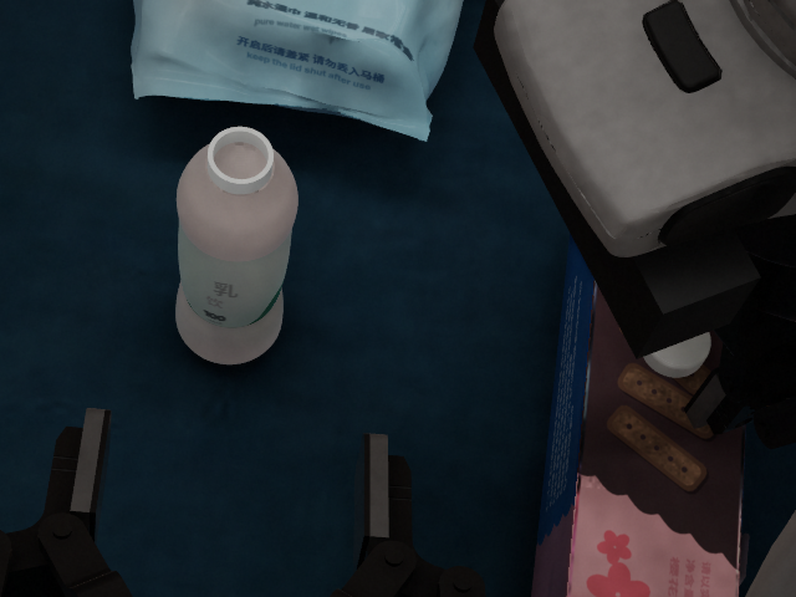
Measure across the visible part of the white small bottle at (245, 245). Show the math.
Actual size ~ 3.5 cm
Opposite edges: (177, 245), (290, 246)
Size in pixels = sqrt((290 - 177)**2 + (246 - 245)**2) = 113 px
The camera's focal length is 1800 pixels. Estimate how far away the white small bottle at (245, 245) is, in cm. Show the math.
Depth = focal length * actual size / size in pixels = 1800 * 3.5 / 113 = 55.8 cm
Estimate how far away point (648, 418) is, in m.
0.575
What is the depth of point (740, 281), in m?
0.397
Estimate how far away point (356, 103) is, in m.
0.618
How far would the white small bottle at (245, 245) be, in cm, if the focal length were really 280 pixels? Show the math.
Depth = focal length * actual size / size in pixels = 280 * 3.5 / 113 = 8.7 cm
